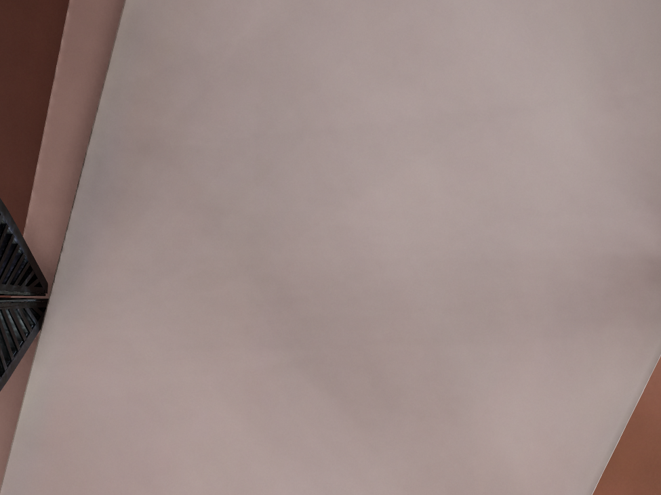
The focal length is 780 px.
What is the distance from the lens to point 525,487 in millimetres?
206

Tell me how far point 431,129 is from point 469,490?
0.096m

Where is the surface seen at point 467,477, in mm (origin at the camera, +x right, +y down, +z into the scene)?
(36, 60, 204)

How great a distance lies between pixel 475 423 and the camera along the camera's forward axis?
0.653 feet

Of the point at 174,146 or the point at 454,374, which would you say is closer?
the point at 174,146

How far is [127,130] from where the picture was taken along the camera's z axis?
172 millimetres

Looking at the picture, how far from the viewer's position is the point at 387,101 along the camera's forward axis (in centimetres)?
17.3

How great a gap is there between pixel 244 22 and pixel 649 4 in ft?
0.289

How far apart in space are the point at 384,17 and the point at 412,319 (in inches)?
2.78

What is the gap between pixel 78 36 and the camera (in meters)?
0.194

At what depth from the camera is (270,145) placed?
6.87 inches

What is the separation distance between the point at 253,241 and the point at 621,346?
95 millimetres

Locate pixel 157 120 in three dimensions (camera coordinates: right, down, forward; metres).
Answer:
(-0.038, -0.028, 0.171)

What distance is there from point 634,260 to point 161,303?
11.4cm

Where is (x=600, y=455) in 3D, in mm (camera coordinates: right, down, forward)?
(70, 54, 204)

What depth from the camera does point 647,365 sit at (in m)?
0.197

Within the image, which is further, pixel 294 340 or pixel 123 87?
pixel 294 340

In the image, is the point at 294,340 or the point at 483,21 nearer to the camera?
the point at 483,21

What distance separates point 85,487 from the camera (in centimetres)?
19.8

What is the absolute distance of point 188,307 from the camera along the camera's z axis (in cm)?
18.5

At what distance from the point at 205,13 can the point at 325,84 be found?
0.029 meters
